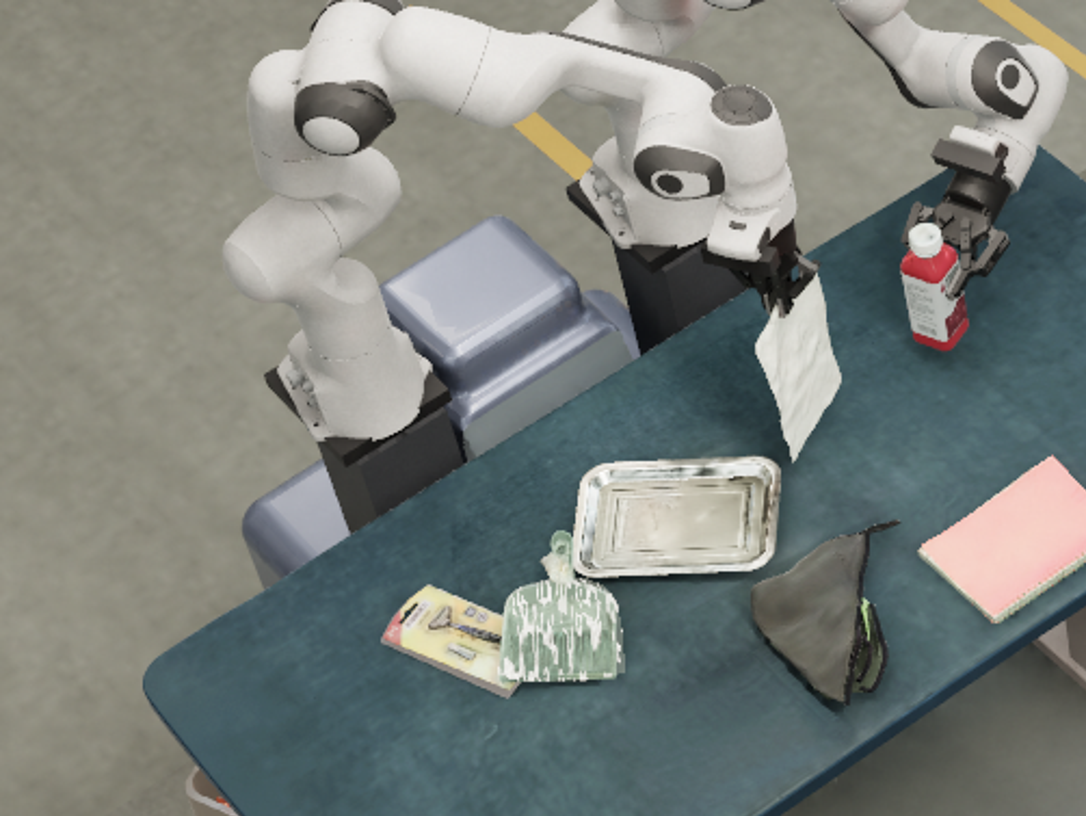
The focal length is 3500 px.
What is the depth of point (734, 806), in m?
4.134
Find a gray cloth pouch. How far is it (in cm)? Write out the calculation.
Pixel: (820, 633)
Endpoints: (750, 600), (876, 613)
Size in the image = sqrt((876 - 750)**2 + (613 - 600)**2) = 127 px
Physical size ~ 15.5 cm
Depth = focal length * physical size / size in the image = 3500 * 15.5 / 127 = 427.2 cm
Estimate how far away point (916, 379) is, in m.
4.530
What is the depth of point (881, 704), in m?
4.197
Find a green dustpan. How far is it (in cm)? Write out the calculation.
Pixel: (541, 637)
Endpoints: (504, 607), (616, 604)
Size in the image = sqrt((616 - 504)**2 + (607 - 604)**2) = 112 px
Physical size ~ 13.9 cm
Depth = focal length * physical size / size in the image = 3500 * 13.9 / 112 = 434.4 cm
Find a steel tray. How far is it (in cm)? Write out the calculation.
Pixel: (667, 537)
Endpoints: (575, 520), (778, 512)
Size in the image = sqrt((778 - 575)**2 + (520 - 512)**2) = 203 px
Physical size ~ 26.0 cm
Depth = focal length * physical size / size in the image = 3500 * 26.0 / 203 = 448.3 cm
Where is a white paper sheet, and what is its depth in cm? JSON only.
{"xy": [799, 349], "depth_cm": 438.2}
